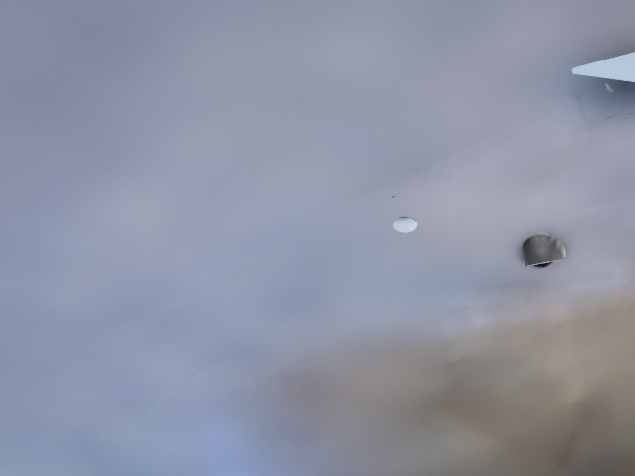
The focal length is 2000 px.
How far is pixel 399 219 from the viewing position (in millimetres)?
2095

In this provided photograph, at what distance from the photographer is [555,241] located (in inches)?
83.67

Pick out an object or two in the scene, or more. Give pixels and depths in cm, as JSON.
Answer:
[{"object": "pale blue panel", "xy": [616, 70], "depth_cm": 191.7}]

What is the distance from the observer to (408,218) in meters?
2.093

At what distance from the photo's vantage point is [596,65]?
6.270ft

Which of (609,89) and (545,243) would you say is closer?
(609,89)

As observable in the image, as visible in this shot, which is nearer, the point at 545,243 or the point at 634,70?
the point at 634,70

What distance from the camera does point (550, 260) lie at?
6.951 ft

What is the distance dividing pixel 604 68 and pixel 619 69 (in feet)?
0.048

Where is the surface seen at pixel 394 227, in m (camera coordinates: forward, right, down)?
(2.105, 0.081, -0.011)

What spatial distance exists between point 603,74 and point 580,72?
0.89 inches

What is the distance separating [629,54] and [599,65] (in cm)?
3.1

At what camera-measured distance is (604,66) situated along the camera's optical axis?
1.912 metres

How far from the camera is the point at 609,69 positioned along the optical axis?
1916 mm

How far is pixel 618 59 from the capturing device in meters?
1.904

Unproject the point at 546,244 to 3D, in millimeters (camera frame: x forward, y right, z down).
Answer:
(2119, 243, 7)

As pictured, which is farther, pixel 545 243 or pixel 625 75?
pixel 545 243

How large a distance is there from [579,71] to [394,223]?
0.947 ft
